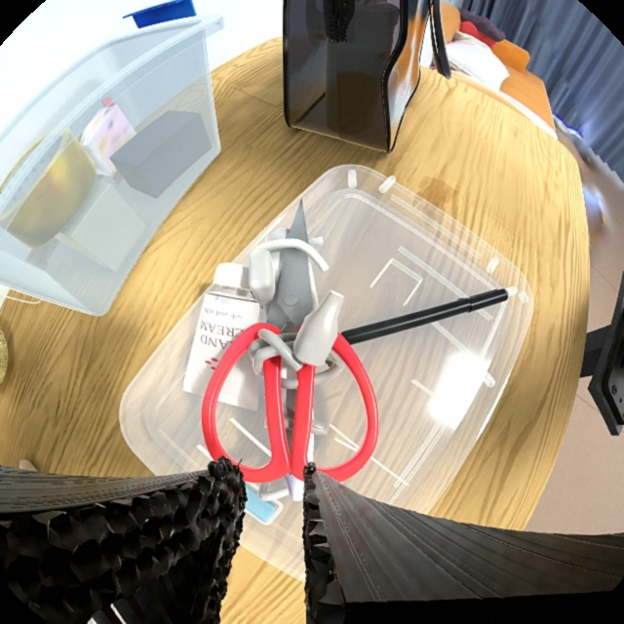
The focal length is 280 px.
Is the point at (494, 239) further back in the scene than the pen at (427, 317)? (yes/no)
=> Yes.
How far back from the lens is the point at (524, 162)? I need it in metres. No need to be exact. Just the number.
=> 0.25
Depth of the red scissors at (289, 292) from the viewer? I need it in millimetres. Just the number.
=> 155
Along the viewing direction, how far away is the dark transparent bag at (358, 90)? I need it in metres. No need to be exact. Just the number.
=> 0.16
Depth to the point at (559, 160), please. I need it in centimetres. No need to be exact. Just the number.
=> 27
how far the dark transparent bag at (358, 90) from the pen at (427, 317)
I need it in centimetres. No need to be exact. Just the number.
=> 17
